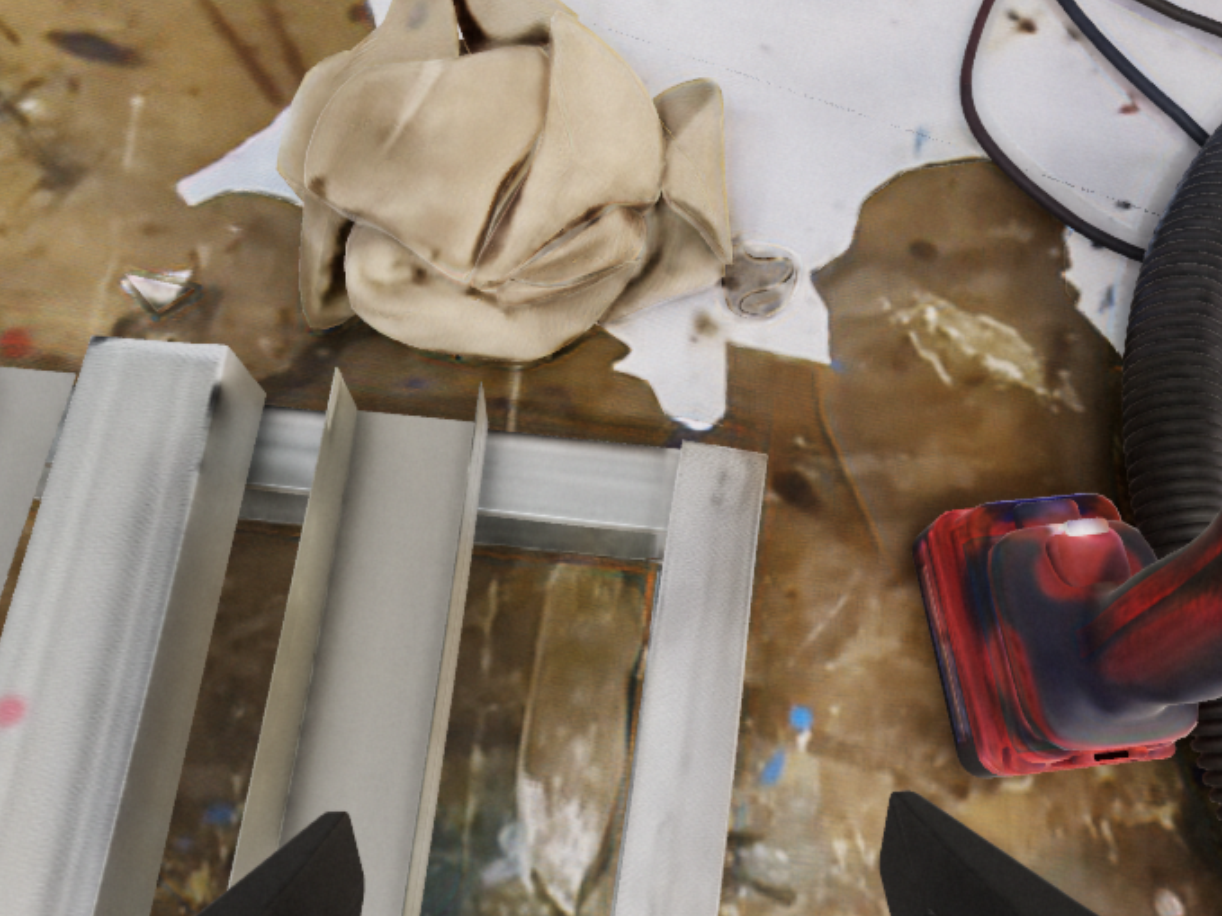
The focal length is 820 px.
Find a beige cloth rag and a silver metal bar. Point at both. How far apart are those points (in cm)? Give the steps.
Beige cloth rag: pixel (488, 153), depth ≈ 31.4 cm
Silver metal bar: pixel (681, 742), depth ≈ 29.8 cm
Difference in the image plane ≈ 23.4 cm
Depth difference = 31.4 − 29.8 = 1.6 cm
Total distance = √(difference in the image plane² + depth difference²) = √(23.4² + 1.6²) = 23.5 cm
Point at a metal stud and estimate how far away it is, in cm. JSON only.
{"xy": [135, 524], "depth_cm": 27.7}
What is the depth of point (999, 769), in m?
0.320
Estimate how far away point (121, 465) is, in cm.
28.3
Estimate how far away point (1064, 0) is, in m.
0.460
